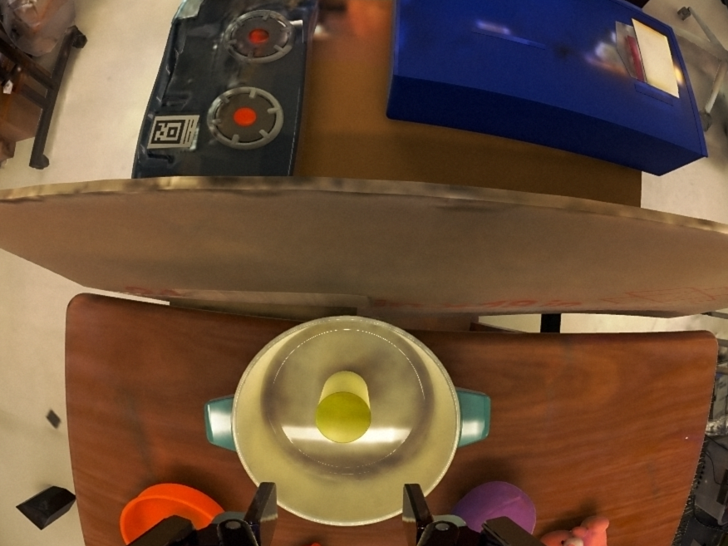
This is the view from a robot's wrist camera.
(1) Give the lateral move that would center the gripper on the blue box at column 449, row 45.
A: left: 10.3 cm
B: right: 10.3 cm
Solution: B
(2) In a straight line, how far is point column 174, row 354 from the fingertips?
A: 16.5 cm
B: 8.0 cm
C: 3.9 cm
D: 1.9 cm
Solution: A
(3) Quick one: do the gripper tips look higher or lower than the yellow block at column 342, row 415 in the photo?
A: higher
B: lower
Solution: B
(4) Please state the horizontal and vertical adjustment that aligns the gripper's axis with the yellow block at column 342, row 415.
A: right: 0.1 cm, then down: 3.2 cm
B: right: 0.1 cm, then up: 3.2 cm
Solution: B
